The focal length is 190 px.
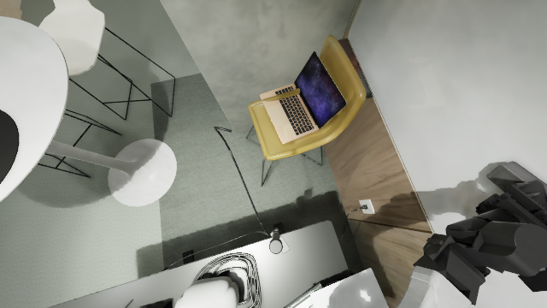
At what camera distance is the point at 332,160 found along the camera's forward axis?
1.575 m

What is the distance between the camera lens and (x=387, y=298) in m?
1.169

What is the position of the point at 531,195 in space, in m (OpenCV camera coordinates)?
(0.474, 0.076, 0.348)

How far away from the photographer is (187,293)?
0.507m

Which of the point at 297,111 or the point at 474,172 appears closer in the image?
the point at 474,172

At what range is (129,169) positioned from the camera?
1486 mm

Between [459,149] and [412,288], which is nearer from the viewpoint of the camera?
[412,288]

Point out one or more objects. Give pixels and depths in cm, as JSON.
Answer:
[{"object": "black cable coil", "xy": [221, 260], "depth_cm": 60.5}, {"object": "high chair", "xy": [83, 50], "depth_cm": 110.7}, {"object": "yellow chair", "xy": [339, 61], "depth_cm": 79.0}, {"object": "rose-gold laptop", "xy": [300, 123], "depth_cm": 96.8}]

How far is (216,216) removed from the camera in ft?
5.149

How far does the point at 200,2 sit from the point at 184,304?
932mm

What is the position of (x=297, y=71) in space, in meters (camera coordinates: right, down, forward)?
(0.140, -0.493, 1.130)

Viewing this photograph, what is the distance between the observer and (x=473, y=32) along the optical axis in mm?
431

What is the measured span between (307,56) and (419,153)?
0.725 metres

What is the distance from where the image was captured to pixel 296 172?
1.653 metres

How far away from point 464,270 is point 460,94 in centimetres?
42.3

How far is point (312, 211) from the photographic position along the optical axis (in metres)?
1.561

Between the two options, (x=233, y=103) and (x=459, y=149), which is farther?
(x=233, y=103)

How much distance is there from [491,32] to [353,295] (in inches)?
28.17
